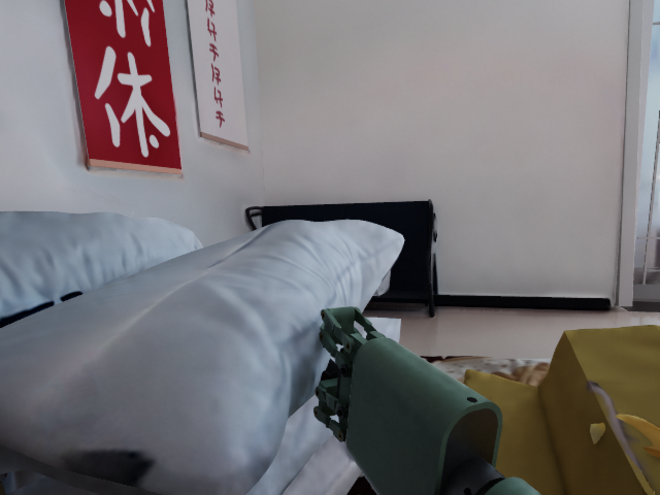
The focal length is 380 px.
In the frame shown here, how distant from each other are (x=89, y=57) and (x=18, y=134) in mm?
393

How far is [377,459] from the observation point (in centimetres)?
23.9

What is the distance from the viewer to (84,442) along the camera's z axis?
188mm

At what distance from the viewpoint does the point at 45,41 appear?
1.148 metres

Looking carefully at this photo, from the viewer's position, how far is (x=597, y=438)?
1.479 ft

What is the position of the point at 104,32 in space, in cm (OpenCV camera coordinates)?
(-80.2, -76.5, 134.0)

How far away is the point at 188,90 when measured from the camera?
6.097 ft

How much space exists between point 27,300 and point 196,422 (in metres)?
0.496

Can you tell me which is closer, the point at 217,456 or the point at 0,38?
the point at 217,456

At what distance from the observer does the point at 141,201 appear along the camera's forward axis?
5.060 feet

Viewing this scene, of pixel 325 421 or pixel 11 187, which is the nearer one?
pixel 325 421

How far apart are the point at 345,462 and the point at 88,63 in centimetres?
145.5

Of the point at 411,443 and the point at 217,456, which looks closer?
the point at 217,456

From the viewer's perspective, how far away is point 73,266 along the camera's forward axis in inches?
24.78

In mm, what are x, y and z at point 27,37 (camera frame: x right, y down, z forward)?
(-879, -609, 1093)

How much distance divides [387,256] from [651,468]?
1.410 ft

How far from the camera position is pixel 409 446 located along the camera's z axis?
0.686 feet

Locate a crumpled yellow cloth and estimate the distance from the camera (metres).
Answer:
(642, 424), 0.428 metres
